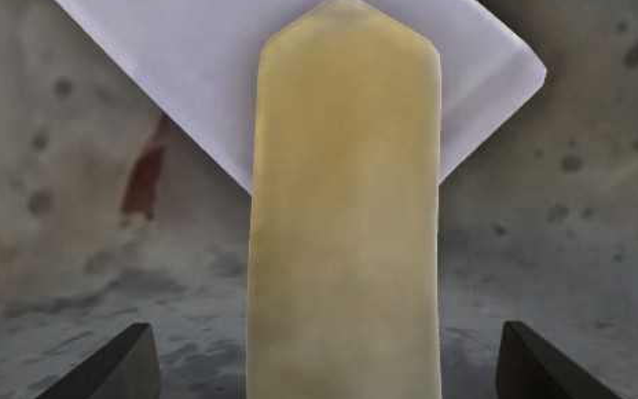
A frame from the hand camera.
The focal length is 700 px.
<question>What's the distance from my viewpoint to the spot at pixel x=41, y=153 in cm? Answer in a sentence.</question>
<answer>The camera is separated from the spot at pixel x=41, y=153 by 16.2 cm.</answer>
<question>Looking at this photo, what's the depth of the yellow soap bar located at x=359, y=124 in cm? Answer in a sentence.</question>
<answer>Judging by eye, the yellow soap bar located at x=359, y=124 is 13.4 cm from the camera.</answer>
<question>What is the depth value of the spot at pixel x=613, y=348 in cm? Answer in a sentence.</question>
<answer>The range from the camera to the spot at pixel x=613, y=348 is 18.7 cm.</answer>
<question>Of the two, the spot at pixel x=292, y=2 and the spot at pixel x=72, y=92, which one is farther back? Answer in a sentence.</question>
<answer>Out of the spot at pixel x=292, y=2 and the spot at pixel x=72, y=92, the one further from the camera is the spot at pixel x=72, y=92.</answer>
<question>Tell me how far into the scene the spot at pixel x=41, y=91 sits, measured from the camera. (in cm) Answer in a sentence.</question>
<answer>The spot at pixel x=41, y=91 appears at a camera distance of 16.3 cm.</answer>
<question>In this picture, how far from the camera is the spot at pixel x=490, y=171 in cm? Answer in a sentence.</question>
<answer>From where the picture was taken, the spot at pixel x=490, y=171 is about 16.7 cm away.</answer>
<question>What's the range from the camera to the spot at pixel x=327, y=373 in cm? Answer in a sentence.</question>
<answer>The spot at pixel x=327, y=373 has a depth from the camera of 13.0 cm.</answer>
